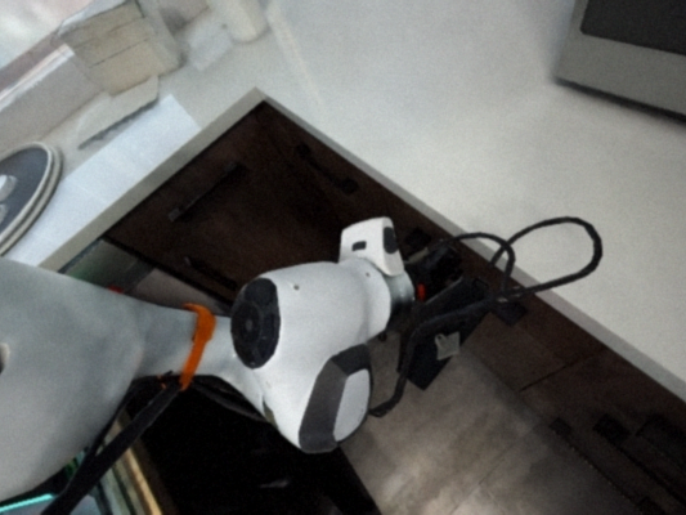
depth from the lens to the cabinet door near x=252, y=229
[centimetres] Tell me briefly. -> Maybe 101.6 centimeters.
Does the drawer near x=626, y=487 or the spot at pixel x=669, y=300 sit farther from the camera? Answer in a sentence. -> It would be the drawer near x=626, y=487.
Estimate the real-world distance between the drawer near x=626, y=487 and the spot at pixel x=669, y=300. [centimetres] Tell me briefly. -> Approximately 70.0 centimeters.
